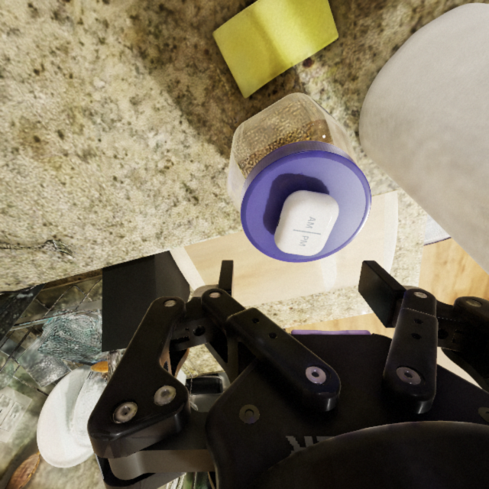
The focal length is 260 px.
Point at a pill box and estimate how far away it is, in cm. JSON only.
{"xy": [309, 234], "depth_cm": 21.8}
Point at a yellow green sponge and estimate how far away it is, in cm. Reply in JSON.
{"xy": [249, 59], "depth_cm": 28.8}
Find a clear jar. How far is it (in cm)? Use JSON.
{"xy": [293, 115], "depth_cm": 24.5}
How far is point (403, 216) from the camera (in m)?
0.566
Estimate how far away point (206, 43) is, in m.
0.295
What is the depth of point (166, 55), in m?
0.302
